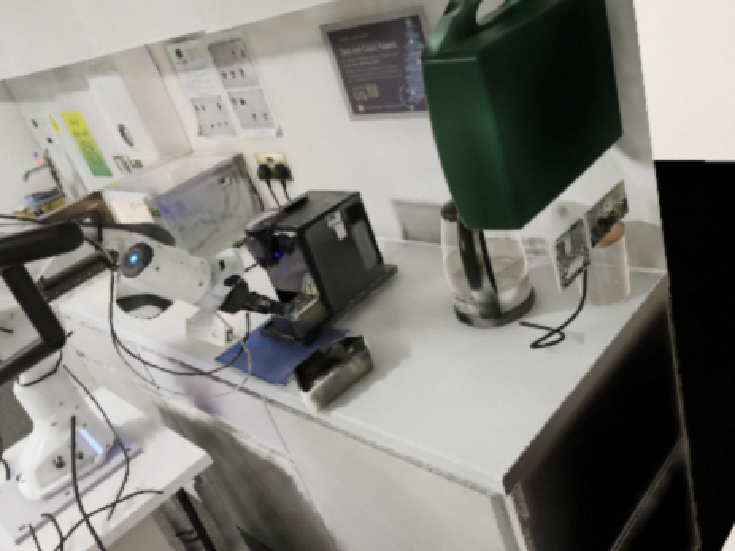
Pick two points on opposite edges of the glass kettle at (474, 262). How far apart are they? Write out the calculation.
Physical size ≈ 15.4 cm
Opposite edges: (444, 269), (524, 252)
Apparent size = √((524 − 444)² + (269 − 252)²) = 82 px
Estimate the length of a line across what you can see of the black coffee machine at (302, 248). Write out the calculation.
Physical size ≈ 27.8 cm
Opposite edges: (281, 206), (339, 320)
Apparent size = √((339 − 281)² + (320 − 206)²) = 128 px
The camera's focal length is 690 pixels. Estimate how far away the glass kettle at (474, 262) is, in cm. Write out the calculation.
Distance = focal length × physical size / apparent size = 690 × 15.4 / 82 = 129.6 cm
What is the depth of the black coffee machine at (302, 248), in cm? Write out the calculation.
Distance = focal length × physical size / apparent size = 690 × 27.8 / 128 = 149.9 cm
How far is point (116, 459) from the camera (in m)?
1.546
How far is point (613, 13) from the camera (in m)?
1.106
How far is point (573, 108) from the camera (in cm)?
100.0
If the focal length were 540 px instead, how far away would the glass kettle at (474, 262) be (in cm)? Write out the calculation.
Distance = focal length × physical size / apparent size = 540 × 15.4 / 82 = 101.4 cm
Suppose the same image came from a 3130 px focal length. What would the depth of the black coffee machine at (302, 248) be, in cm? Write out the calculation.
Distance = focal length × physical size / apparent size = 3130 × 27.8 / 128 = 679.8 cm
